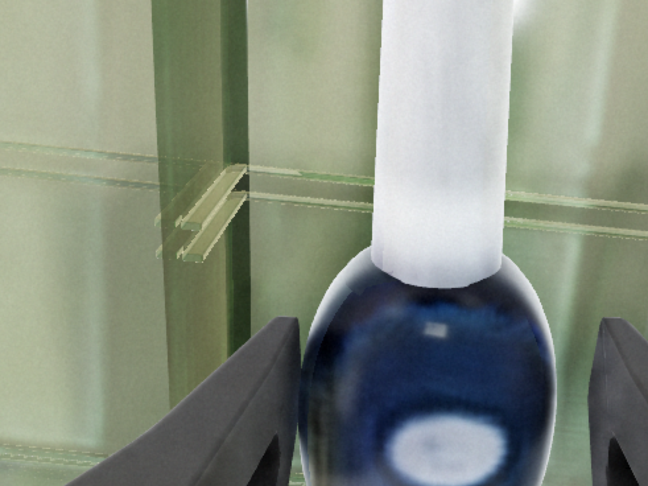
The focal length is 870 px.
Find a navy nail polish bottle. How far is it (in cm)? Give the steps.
Location: (387, 420)
Opposite edges: (298, 396), (556, 396)
Size in the image = 556 - 298 = 258 px
Real size ≈ 3.2 cm
Distance = focal length × real size / size in the image = 870 × 3.2 / 258 = 10.8 cm
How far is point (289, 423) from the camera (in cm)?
10.9
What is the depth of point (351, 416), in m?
0.11
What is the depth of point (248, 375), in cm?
9.2
